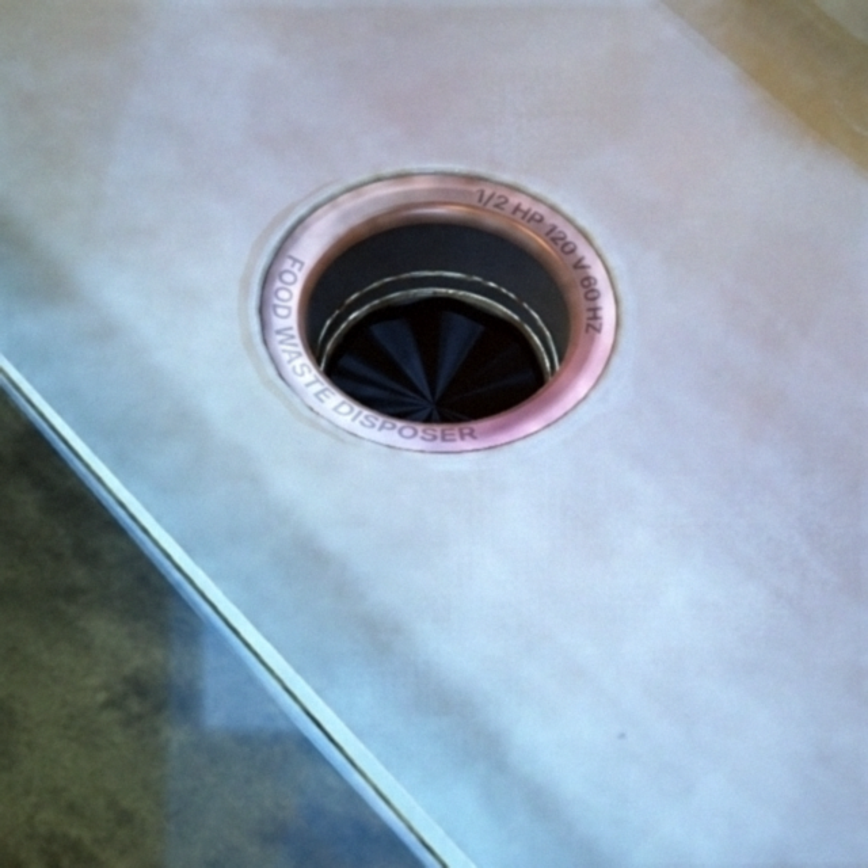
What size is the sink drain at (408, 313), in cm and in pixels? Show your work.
Real size ≈ 11.4 cm
Endpoints: (259, 313), (615, 313)
Size in pixels = 615 − 259 = 356 px
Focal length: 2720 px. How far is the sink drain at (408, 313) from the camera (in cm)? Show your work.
Depth = focal length × real size / size in pixels = 2720 × 11.4 / 356 = 87.1 cm
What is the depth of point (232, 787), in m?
0.51
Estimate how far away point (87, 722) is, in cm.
51.8
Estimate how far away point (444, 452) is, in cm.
84.0
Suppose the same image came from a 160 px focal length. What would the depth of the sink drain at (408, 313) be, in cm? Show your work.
Depth = focal length × real size / size in pixels = 160 × 11.4 / 356 = 5.1 cm
